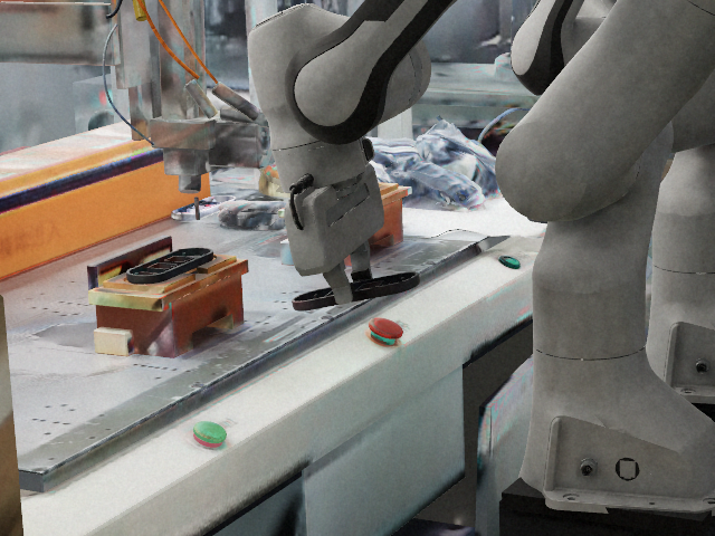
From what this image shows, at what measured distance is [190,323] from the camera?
2.052m

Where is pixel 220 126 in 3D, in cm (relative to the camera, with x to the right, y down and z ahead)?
(-15.1, -15.6, 206.0)

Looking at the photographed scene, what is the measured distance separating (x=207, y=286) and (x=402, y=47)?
477 mm

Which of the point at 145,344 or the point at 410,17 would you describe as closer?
the point at 410,17

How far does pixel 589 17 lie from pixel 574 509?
0.751 meters

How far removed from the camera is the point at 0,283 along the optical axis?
2.393 meters

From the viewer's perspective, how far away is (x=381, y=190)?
2.482 m

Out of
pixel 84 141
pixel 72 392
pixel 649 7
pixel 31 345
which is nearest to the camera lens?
pixel 649 7

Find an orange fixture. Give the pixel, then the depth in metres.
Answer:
(116, 302), 2.028 metres

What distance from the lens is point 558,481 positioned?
181.9cm

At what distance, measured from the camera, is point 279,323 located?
2.152m

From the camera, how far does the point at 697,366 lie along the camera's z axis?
211.0cm

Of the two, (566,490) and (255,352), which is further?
(255,352)

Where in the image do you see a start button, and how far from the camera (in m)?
[203, 433], 1.842 m

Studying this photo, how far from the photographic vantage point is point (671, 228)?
2105mm

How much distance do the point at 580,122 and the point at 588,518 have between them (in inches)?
15.24

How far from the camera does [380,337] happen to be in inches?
85.68

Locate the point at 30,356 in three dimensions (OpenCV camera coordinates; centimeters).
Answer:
(-36.0, 9.8, 205.7)

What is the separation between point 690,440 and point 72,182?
1067 mm
